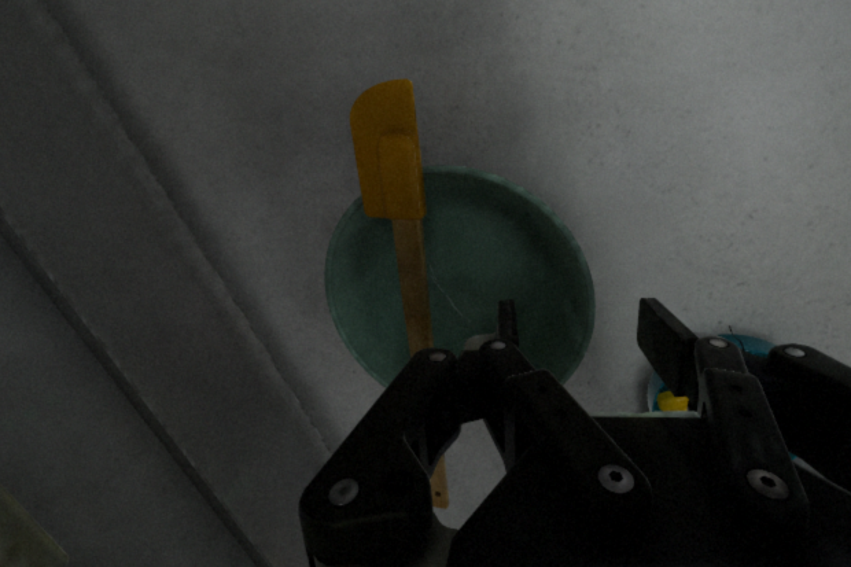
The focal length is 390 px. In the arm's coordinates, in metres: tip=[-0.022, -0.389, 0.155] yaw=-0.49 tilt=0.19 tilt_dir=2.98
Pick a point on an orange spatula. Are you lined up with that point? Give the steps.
Orange spatula: pixel (378, 114)
Spot straight below the gripper: (571, 257)
Offset right in the picture ≈ -0.099 m
Offset up in the picture ≈ 0.083 m
Picture right, in the arm's axes = (cos(yaw), sin(yaw)) = (cos(-0.49), sin(-0.49)) = (0.882, -0.471)
Picture up, in the arm's axes = (-sin(yaw), cos(yaw)) = (0.471, 0.882)
Move = offset right × picture right + offset up × picture up = -0.099 × (0.882, -0.471) + 0.083 × (0.471, 0.882) = (-0.048, 0.120) m
Goal = tip + move = (-0.022, -0.389) + (-0.048, 0.120) = (-0.070, -0.269) m
Length of the move = √((-0.048)² + 0.120²) = 0.129 m
Lined up (within 0.02 m)? 0.129 ≥ 0.02, so no
